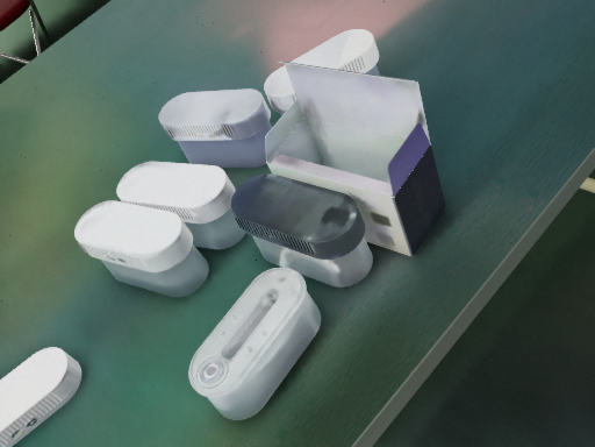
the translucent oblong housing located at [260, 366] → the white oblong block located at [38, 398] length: 276 mm.
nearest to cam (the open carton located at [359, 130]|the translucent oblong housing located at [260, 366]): The translucent oblong housing.
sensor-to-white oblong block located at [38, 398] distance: 720 mm.
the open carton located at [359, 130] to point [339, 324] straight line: 220 mm.
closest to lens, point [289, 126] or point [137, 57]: Point [289, 126].
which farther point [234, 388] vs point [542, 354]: Point [542, 354].
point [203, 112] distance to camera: 880 mm.
